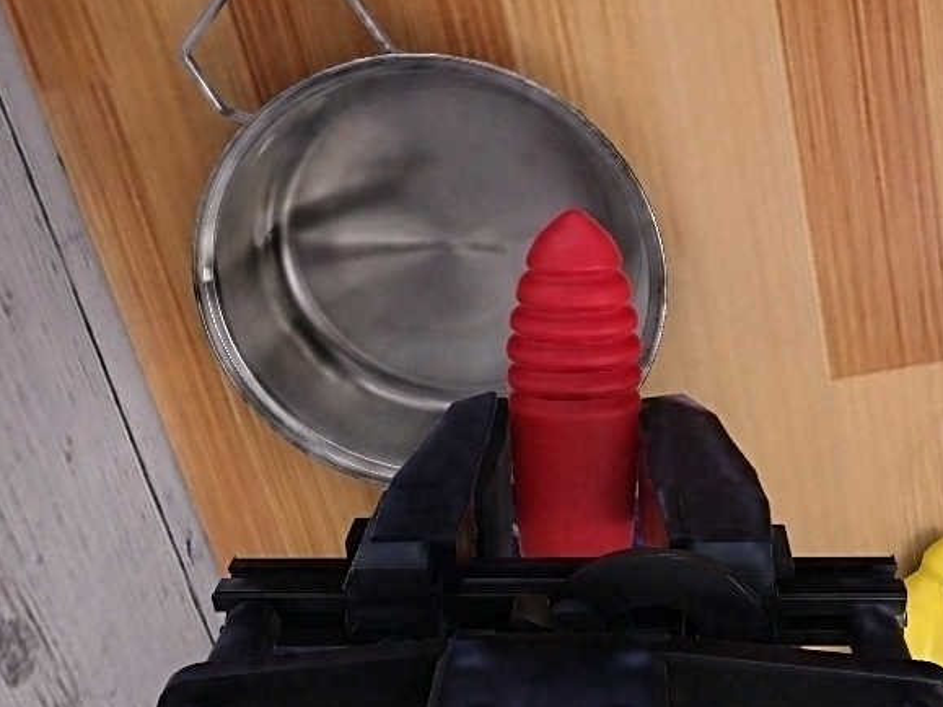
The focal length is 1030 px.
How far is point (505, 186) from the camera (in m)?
0.246
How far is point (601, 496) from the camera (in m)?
0.183
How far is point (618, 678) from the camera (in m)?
0.124
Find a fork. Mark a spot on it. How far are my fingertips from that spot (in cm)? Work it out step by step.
Where the fingertips would meet: pixel (577, 435), depth ≈ 19.5 cm
Fork: pixel (577, 315), depth ≈ 17.6 cm
Forward = object depth − fingertip depth = 17.6 − 19.5 = -1.9 cm
Right of the fingertips ≈ 0.1 cm
Down from the fingertips ≈ -2.5 cm
Total distance = √(forward² + right² + down²) = √((-1.9)² + 0.1² + (-2.5)²) = 3.1 cm
